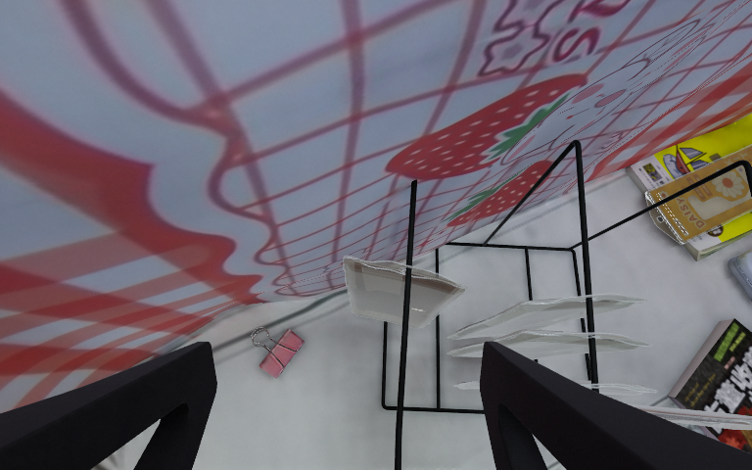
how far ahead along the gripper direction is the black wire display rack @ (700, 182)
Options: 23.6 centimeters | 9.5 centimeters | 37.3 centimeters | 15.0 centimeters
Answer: 23.6 centimeters
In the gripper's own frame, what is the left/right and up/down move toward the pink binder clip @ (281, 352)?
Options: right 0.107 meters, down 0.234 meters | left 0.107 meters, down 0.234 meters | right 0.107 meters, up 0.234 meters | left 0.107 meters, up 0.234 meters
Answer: left 0.107 meters, down 0.234 meters
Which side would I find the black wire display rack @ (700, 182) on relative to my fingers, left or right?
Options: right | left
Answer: right
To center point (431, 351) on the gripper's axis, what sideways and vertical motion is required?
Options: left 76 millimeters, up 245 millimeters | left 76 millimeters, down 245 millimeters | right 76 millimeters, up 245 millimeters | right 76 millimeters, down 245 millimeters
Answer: right 76 millimeters, down 245 millimeters
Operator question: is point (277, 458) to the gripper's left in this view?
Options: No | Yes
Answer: Yes
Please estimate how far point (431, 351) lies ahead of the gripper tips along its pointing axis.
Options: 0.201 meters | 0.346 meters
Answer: 0.346 meters
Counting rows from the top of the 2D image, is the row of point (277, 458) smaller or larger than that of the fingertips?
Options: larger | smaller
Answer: larger
